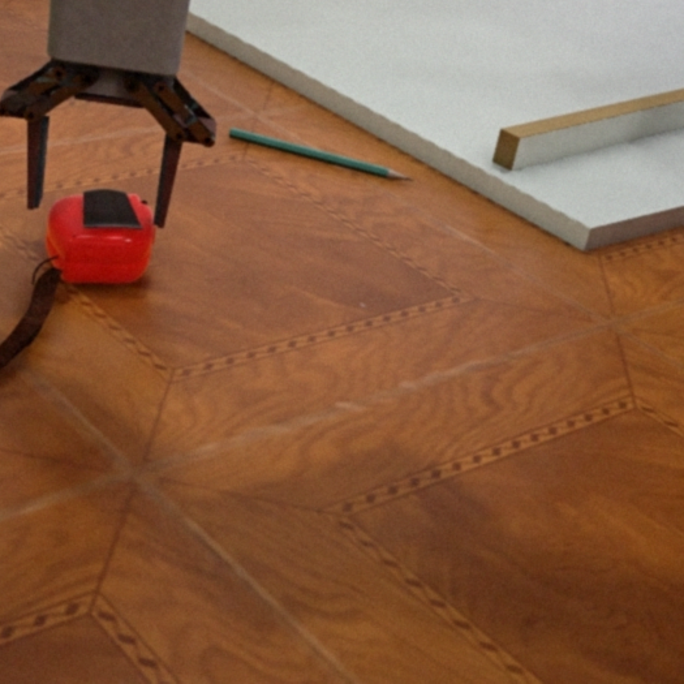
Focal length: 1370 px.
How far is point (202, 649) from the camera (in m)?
0.61
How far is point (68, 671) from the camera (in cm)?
59.0
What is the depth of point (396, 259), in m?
1.00
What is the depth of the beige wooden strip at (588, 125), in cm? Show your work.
True size ≈ 3.6 cm
Opposite edges: (585, 109), (594, 149)
Size in pixels = √((594 − 585)² + (149 − 109)²) = 41 px
Depth = focal length × true size ÷ size in pixels = 1370 × 3.6 ÷ 41 = 120.3 cm
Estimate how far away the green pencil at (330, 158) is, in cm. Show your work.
True size ≈ 16.0 cm
Opposite edges: (229, 132), (412, 180)
Size in pixels = √((412 − 229)² + (180 − 132)²) = 189 px
Depth = focal length × true size ÷ size in pixels = 1370 × 16.0 ÷ 189 = 116.0 cm
